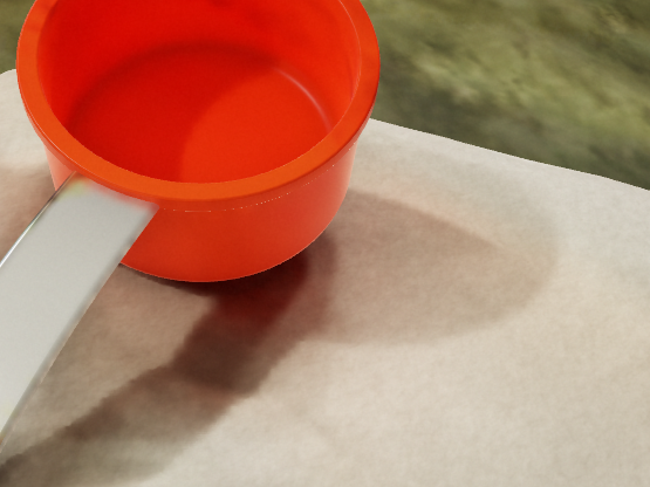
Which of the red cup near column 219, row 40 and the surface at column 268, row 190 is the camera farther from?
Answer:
red cup near column 219, row 40
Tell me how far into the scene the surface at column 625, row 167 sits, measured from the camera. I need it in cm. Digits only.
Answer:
29.8
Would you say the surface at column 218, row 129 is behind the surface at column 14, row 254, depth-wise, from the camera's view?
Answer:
yes
